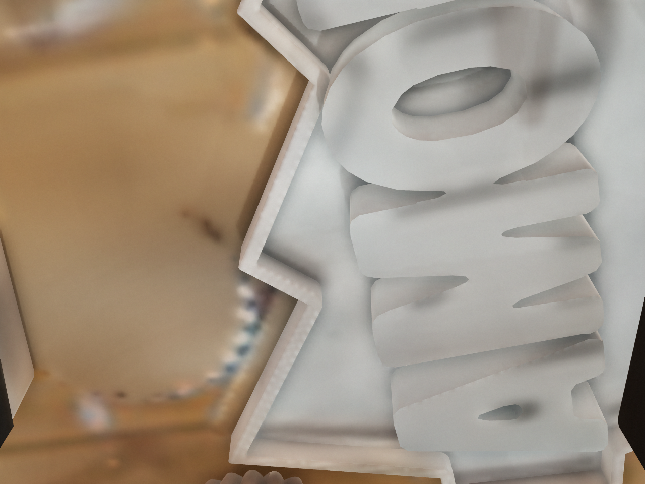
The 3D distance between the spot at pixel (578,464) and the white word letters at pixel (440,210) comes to 3 inches.
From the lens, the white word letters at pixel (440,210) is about 5 inches away.
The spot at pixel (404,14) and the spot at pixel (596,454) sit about 5 inches from each other.
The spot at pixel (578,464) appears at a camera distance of 7 inches.
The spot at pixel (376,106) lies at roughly 4 inches from the camera.
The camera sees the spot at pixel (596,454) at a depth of 7 inches.
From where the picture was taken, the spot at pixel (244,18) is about 4 inches away.
